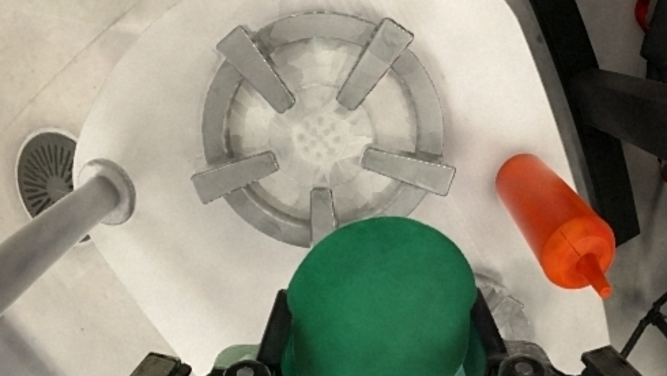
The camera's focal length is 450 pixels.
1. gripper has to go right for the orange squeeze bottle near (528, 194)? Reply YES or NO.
YES
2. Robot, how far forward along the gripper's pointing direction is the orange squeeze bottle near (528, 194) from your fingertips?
approx. 2.7 in
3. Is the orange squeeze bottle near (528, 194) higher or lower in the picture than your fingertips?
higher
